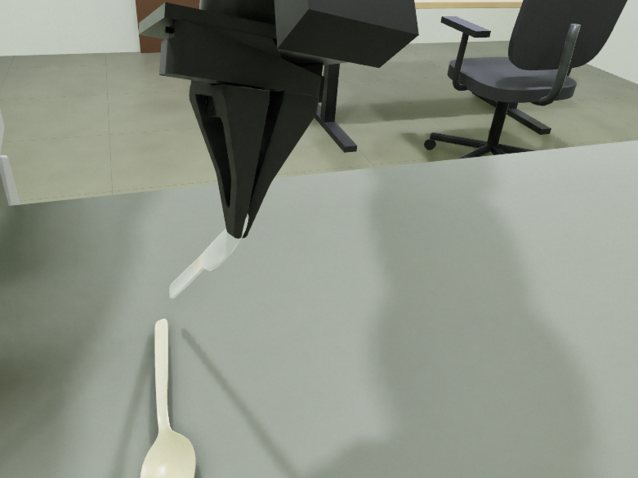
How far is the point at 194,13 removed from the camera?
0.697 feet

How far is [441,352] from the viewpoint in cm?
41.3

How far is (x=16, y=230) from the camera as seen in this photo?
503 millimetres

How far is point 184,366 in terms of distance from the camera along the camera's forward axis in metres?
0.383

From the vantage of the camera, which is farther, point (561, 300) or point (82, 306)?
point (561, 300)

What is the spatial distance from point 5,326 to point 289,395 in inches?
8.73

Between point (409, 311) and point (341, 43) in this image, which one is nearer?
point (341, 43)

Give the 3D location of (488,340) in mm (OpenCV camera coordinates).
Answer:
(131, 78, 428)

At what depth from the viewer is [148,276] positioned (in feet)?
1.512

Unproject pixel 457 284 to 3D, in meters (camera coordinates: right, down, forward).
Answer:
(0.123, 0.039, 0.483)

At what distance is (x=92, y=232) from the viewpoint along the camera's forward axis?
1.667 ft

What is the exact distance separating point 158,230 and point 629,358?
0.418 meters

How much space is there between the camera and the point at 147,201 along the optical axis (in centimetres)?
56.1

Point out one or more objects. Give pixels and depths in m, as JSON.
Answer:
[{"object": "spoon", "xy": [159, 468], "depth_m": 0.319}, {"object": "knife", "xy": [211, 261], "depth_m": 0.311}]

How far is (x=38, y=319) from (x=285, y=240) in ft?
0.726

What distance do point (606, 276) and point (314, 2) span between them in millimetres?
452

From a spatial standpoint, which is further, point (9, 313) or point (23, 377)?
point (9, 313)

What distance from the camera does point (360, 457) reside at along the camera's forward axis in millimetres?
336
